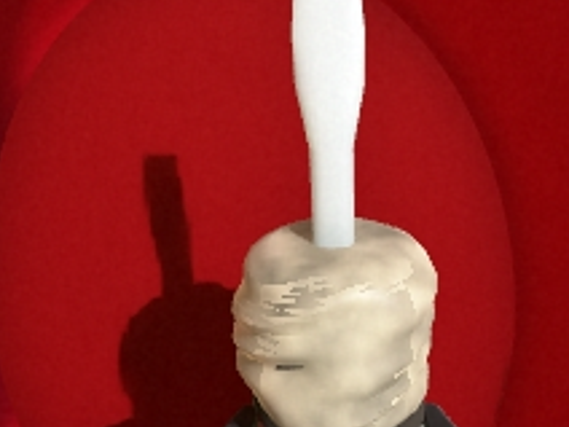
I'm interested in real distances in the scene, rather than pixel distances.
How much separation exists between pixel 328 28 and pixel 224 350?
0.102m

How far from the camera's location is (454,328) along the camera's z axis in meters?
0.152

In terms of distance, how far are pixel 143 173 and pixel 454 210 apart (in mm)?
72

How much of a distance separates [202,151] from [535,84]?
72 mm

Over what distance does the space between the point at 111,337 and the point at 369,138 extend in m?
0.078

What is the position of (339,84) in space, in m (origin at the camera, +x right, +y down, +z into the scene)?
(0.007, -0.016, 0.075)

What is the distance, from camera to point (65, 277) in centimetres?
15.1

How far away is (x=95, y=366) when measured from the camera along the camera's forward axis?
0.158m

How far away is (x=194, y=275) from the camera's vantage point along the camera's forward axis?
0.492 ft

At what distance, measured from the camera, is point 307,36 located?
7.3 centimetres

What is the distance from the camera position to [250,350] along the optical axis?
0.263ft

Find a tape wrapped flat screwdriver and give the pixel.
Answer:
(301, 345)

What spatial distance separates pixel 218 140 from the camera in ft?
0.458

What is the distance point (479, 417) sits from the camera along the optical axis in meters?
0.160

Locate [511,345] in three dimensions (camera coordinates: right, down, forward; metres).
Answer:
(0.059, 0.034, 0.153)
